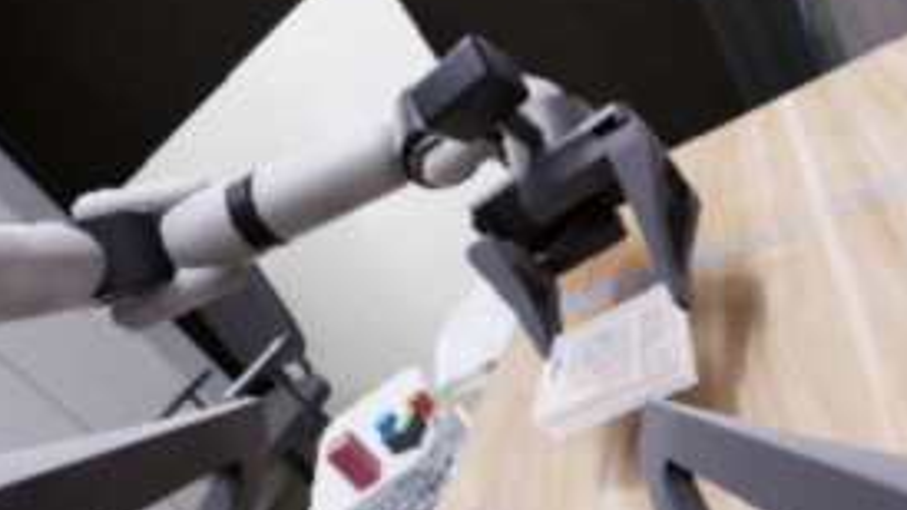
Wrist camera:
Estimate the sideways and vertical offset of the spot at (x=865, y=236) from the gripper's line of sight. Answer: 20.3 cm to the right, 0.2 cm up
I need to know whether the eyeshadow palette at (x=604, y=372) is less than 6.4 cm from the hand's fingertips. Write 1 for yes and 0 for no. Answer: 0
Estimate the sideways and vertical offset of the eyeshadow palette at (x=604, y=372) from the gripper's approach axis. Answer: 6.1 cm to the right, 4.1 cm down
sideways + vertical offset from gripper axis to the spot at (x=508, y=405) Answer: 3.2 cm to the right, 11.4 cm down
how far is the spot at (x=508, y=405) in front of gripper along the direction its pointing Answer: approx. 20.8 cm
